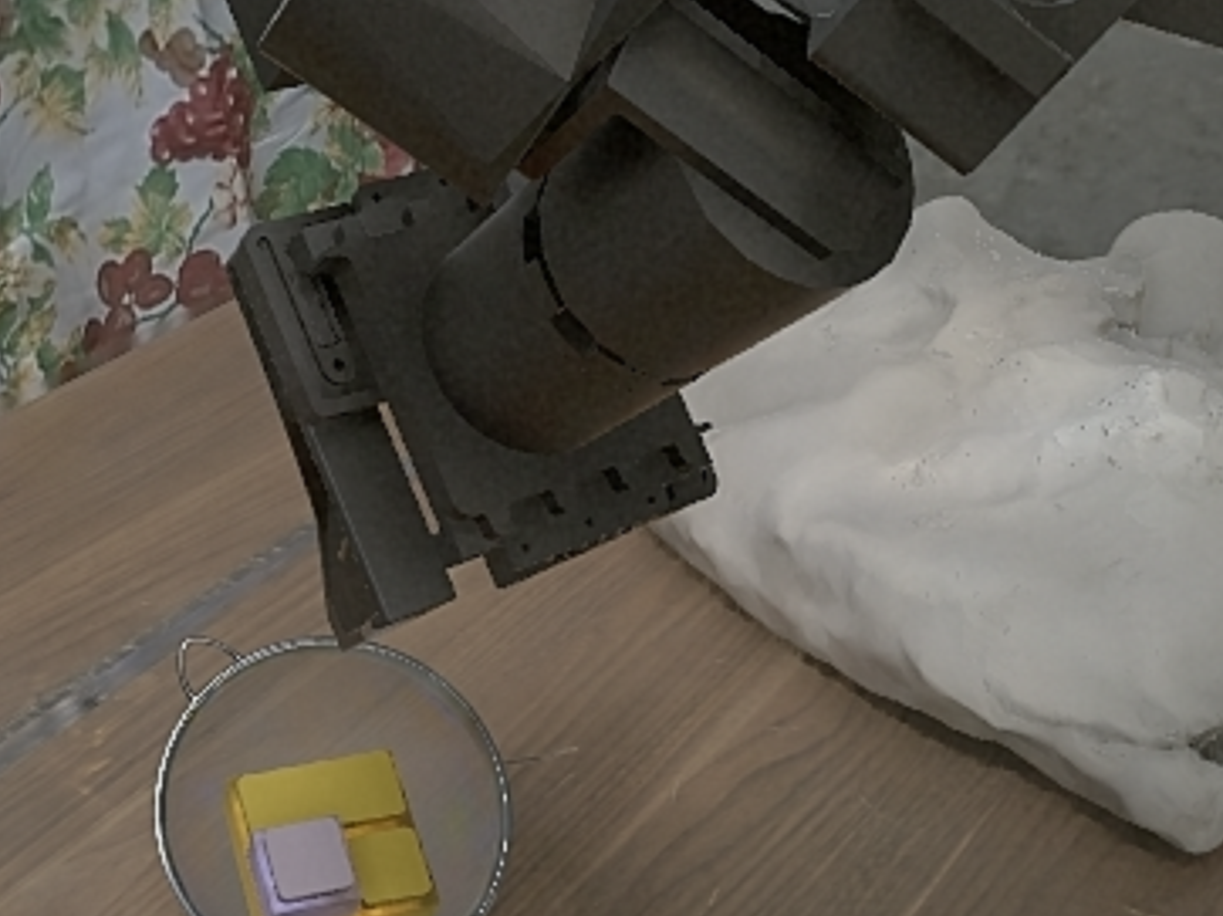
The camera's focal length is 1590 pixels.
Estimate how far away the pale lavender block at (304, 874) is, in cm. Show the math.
Real size ≈ 3.6 cm
Edges: (253, 885), (354, 864)
Apparent size = √((354 − 253)² + (885 − 864)²) = 103 px
Depth = focal length × real size ÷ apparent size = 1590 × 3.6 ÷ 103 = 55.6 cm
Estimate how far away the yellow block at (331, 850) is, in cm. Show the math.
Real size ≈ 6.5 cm
Edges: (240, 871), (417, 831)
Apparent size = √((417 − 240)² + (871 − 831)²) = 181 px
Depth = focal length × real size ÷ apparent size = 1590 × 6.5 ÷ 181 = 57.1 cm
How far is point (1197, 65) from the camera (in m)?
0.946
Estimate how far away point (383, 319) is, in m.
0.372
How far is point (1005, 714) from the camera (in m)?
0.629
